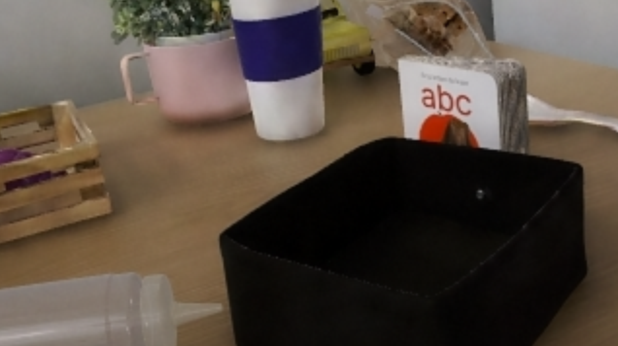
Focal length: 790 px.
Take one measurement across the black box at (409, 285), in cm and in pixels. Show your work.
Real span ≈ 18.1 cm
Endpoints: (223, 262), (563, 304)
Span in the image = √((563 − 223)² + (304 − 262)²) = 343 px
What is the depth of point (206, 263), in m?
0.53
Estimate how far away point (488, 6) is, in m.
1.22
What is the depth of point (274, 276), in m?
0.38
